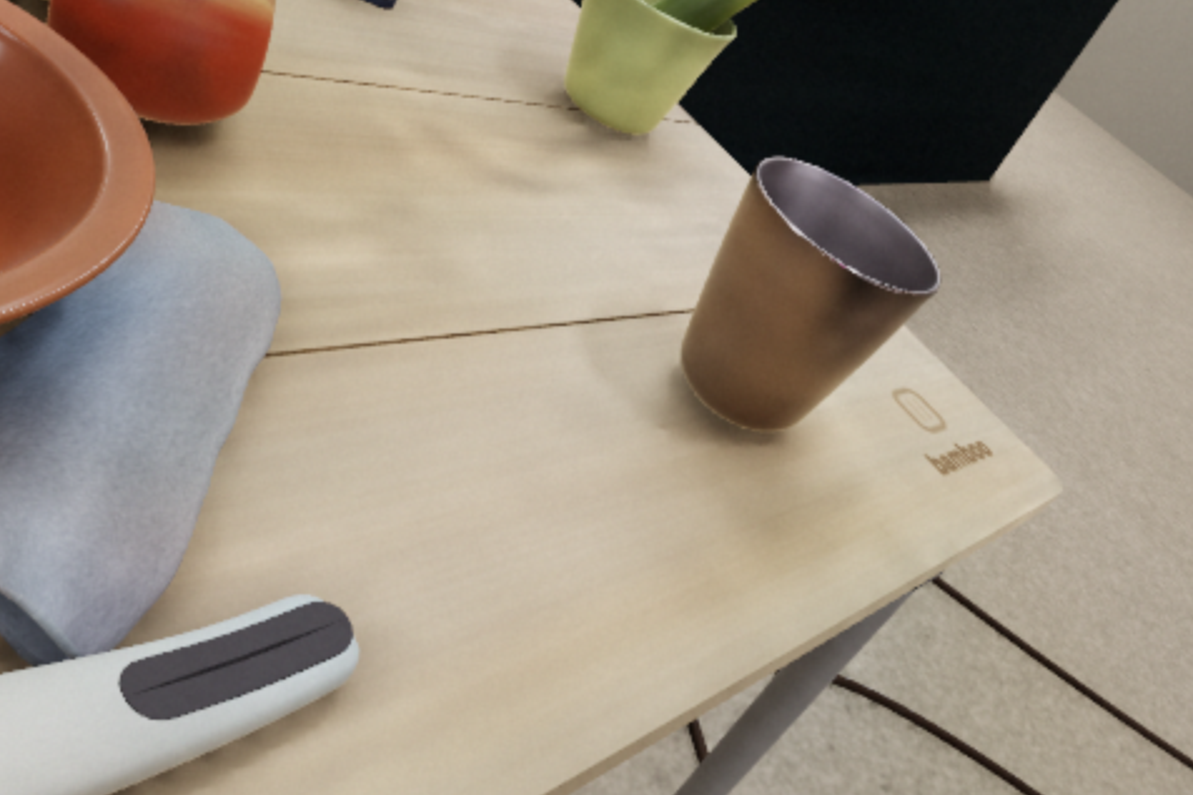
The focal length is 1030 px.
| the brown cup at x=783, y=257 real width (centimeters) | 6.5 |
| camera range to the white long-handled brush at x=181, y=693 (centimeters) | 19.4 |
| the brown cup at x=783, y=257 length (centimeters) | 10.1 |
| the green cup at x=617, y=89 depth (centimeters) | 50.9 |
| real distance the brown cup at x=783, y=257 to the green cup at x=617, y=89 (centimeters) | 22.0 |
